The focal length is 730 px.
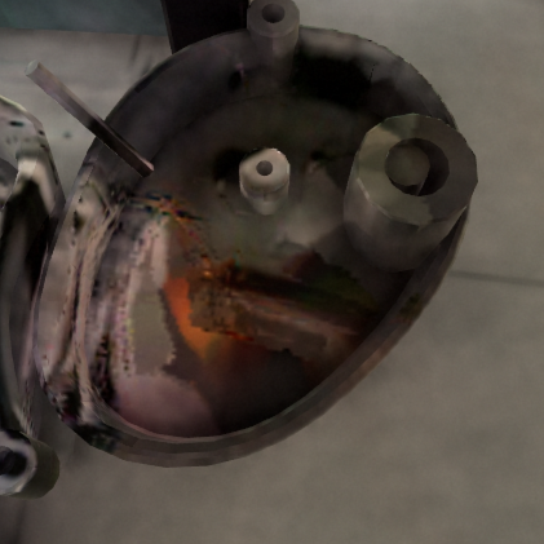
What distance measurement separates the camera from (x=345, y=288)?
27.9 centimetres

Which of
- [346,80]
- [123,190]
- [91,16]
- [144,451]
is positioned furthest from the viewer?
[91,16]

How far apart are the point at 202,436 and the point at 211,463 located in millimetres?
24

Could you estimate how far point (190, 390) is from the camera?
261mm

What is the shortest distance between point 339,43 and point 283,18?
26 millimetres

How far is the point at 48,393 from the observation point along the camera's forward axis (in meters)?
0.228

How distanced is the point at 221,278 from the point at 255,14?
92mm

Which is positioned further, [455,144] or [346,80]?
[346,80]

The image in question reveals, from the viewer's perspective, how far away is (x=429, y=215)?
0.238 metres

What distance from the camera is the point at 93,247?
24.8cm

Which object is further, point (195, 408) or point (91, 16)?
point (91, 16)

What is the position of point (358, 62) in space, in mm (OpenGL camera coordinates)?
(32, 77, -267)

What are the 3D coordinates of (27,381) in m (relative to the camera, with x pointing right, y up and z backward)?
(-0.077, -0.035, -0.230)

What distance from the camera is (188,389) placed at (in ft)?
0.855

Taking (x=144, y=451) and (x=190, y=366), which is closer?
(x=144, y=451)

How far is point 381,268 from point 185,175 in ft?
0.274

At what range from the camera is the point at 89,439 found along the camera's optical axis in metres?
0.229

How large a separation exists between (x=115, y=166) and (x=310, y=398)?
10.3 centimetres

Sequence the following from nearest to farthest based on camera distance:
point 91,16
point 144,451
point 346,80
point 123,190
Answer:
1. point 144,451
2. point 123,190
3. point 346,80
4. point 91,16

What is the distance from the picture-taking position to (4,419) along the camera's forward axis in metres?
0.210

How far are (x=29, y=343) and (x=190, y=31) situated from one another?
0.121m

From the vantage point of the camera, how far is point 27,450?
0.665 feet

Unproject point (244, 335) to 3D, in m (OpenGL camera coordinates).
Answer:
(-0.010, -0.023, -0.267)
